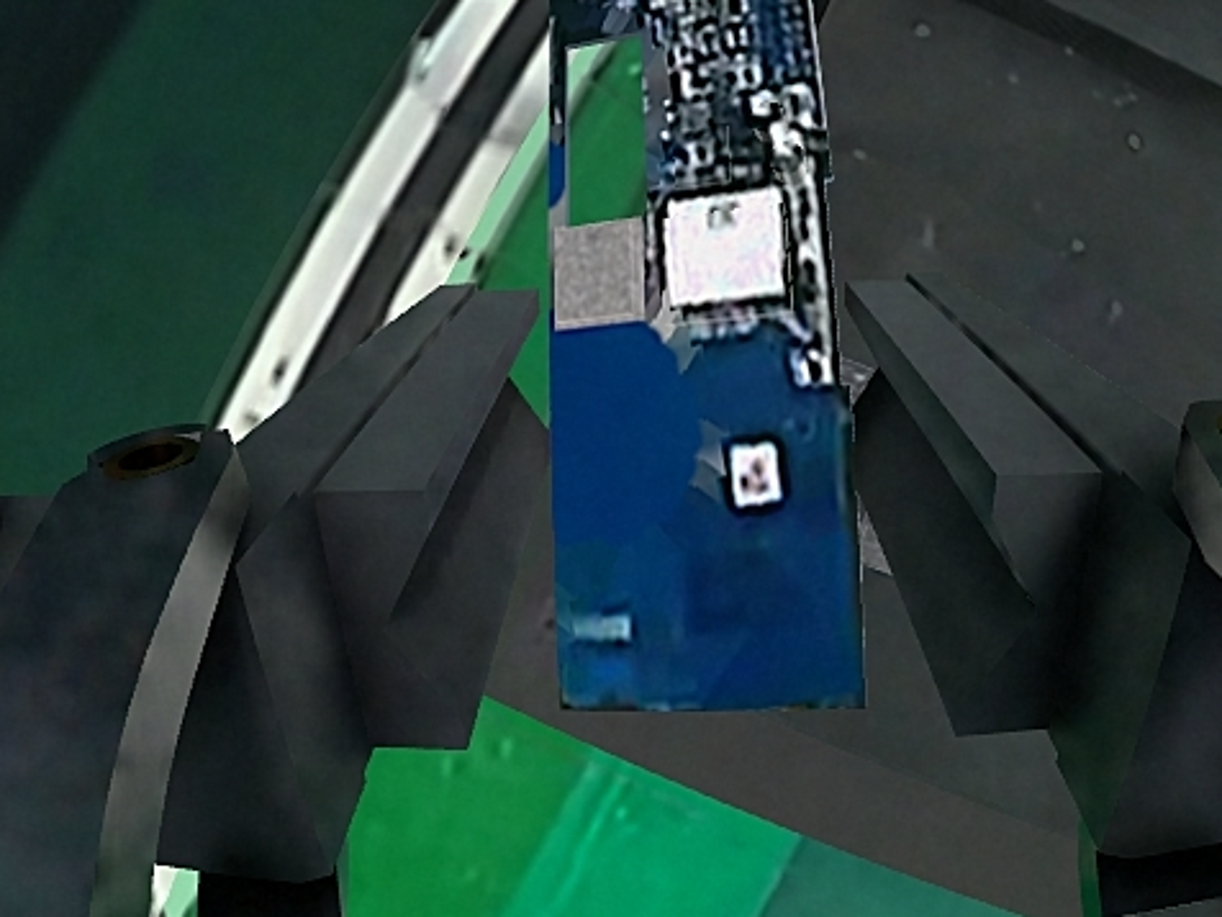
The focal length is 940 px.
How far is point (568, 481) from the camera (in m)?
0.12
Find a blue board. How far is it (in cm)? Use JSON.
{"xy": [666, 586], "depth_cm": 11.0}
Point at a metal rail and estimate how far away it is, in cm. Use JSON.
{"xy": [450, 155], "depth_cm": 19.5}
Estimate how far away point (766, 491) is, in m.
0.11
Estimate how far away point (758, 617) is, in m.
0.11
